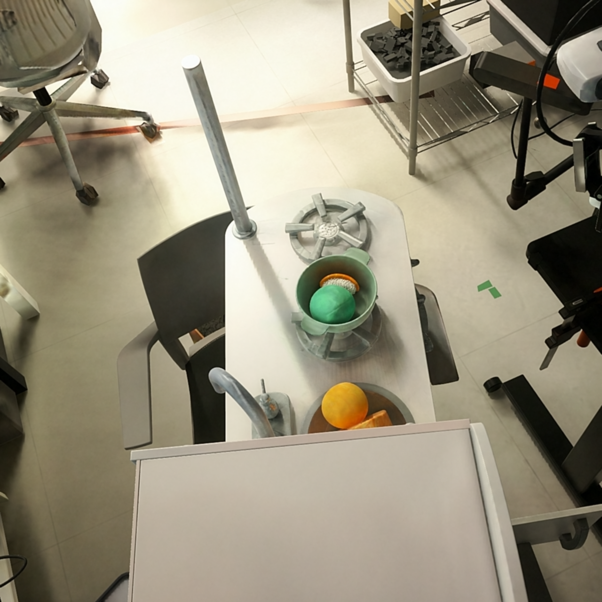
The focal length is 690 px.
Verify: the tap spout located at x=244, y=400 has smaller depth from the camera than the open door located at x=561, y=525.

yep

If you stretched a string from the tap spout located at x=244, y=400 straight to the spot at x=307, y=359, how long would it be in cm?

20.8

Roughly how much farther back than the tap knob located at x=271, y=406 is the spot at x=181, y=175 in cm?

150.9

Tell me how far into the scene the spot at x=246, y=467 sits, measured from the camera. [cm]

57.6

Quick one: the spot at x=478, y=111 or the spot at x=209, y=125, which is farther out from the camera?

spot at x=478, y=111

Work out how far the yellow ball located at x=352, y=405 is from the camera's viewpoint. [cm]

94.8

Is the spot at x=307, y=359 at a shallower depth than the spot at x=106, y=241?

yep

